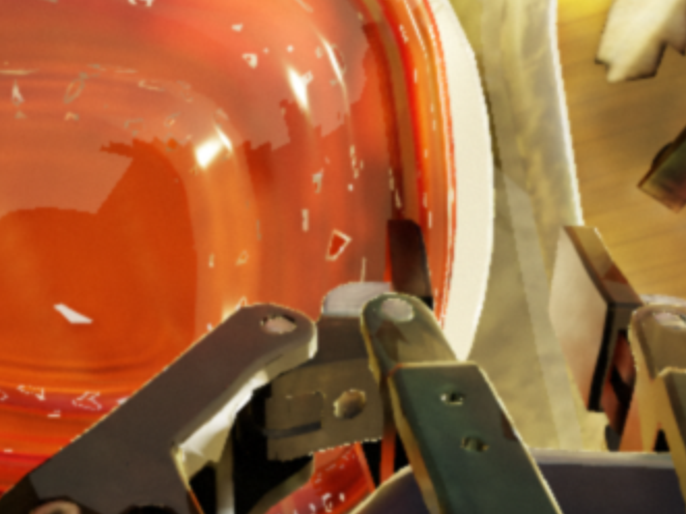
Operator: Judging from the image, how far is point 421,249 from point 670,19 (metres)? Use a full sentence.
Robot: The vector from point 421,249 to point 670,19 has a length of 1.095 m.
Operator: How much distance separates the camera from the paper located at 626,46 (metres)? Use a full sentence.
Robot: From the lens, the paper located at 626,46 is about 1.124 m away.
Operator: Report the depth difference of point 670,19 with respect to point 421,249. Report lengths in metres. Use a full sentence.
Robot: The depth of point 670,19 minus the depth of point 421,249 comes out to 0.959 m.
